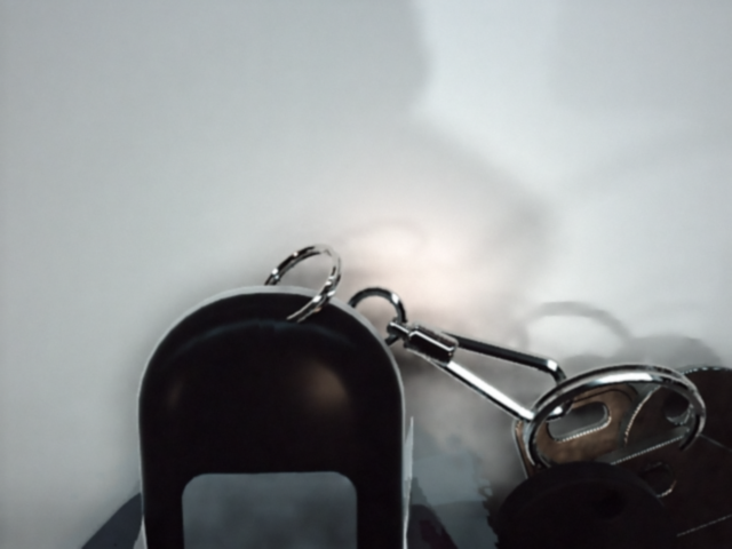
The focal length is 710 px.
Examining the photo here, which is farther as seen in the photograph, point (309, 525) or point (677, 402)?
point (677, 402)

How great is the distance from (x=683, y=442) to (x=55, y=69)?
10.5 centimetres

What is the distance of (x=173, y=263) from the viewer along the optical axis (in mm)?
109

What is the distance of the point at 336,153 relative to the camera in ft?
0.353

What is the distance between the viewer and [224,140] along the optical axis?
0.350 feet

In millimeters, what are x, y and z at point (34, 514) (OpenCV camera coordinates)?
(-53, 38, 115)

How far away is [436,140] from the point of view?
108 mm

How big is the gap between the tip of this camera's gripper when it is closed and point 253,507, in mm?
14

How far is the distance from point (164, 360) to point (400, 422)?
0.106ft

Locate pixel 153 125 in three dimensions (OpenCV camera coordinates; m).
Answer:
(-0.031, -0.022, 0.106)

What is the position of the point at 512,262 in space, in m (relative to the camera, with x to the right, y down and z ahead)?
(0.023, -0.002, 0.111)

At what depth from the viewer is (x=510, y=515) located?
99mm

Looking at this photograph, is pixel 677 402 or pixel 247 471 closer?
pixel 247 471

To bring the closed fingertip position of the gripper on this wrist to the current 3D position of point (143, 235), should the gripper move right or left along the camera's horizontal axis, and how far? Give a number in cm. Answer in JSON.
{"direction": "left", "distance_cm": 2.1}

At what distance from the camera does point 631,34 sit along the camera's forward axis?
0.107 meters

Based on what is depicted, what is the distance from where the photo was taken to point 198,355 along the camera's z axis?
0.092 metres

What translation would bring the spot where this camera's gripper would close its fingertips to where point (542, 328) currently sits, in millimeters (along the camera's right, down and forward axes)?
(41, -29, 7)

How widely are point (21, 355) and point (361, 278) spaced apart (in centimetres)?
5.4

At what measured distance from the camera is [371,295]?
0.099 metres

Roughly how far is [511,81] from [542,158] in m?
0.012

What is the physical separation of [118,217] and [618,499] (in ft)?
0.274

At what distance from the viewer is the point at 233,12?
0.104 m
